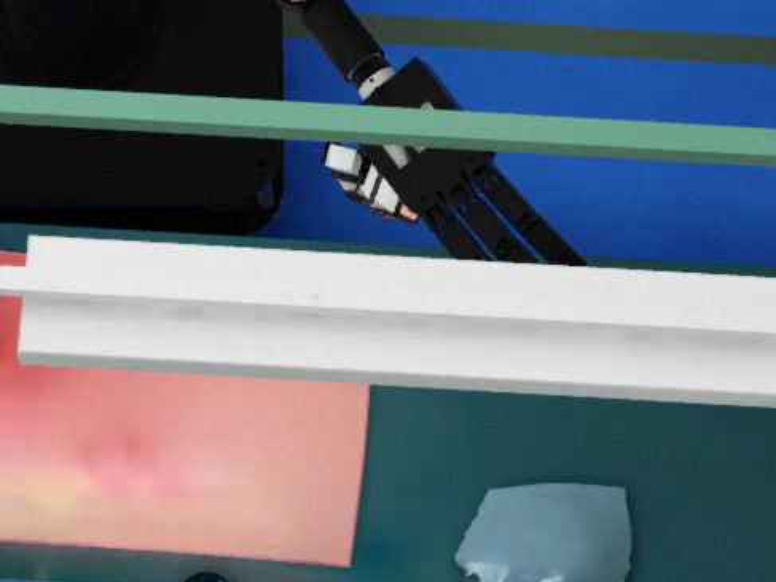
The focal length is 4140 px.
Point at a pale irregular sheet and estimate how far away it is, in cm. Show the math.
Location: (510, 536)
Endpoints: (459, 565), (630, 540)
Span in the image = sqrt((630 - 459)^2 + (565 - 540)^2) = 173 px
Real span ≈ 20.2 cm
Distance from the camera = focal length * real span / span in the image = 4140 * 20.2 / 173 = 483.4 cm
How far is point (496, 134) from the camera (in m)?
3.890
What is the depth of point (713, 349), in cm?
386.5
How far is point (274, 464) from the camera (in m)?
4.858
